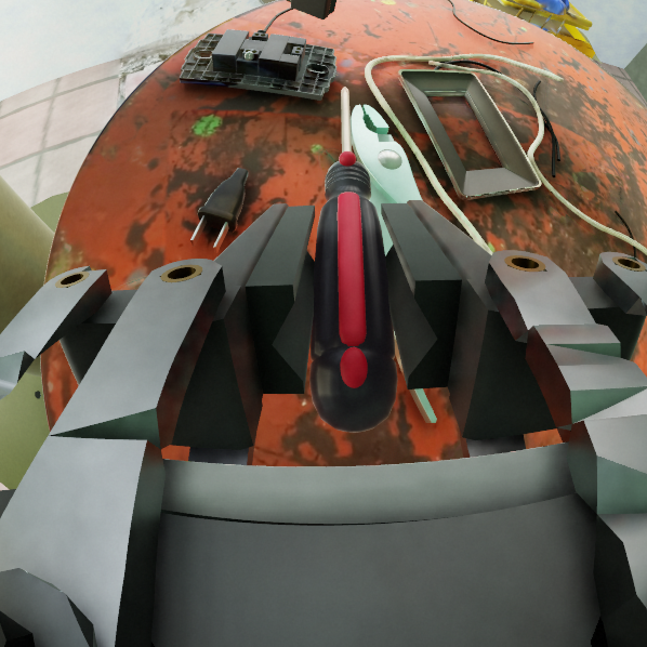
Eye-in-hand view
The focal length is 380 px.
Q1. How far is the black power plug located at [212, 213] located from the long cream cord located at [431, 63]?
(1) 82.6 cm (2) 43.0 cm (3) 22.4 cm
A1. (3)

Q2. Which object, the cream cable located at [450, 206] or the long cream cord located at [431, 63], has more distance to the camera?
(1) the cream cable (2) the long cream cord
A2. (2)

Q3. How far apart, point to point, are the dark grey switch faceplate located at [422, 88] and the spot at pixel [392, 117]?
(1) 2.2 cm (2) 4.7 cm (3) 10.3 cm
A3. (2)

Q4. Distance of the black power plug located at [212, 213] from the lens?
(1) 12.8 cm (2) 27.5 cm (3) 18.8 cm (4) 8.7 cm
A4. (3)

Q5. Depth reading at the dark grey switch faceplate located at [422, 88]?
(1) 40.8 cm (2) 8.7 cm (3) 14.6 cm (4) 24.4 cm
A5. (4)

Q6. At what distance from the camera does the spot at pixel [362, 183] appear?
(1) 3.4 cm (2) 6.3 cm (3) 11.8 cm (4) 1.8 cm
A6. (3)

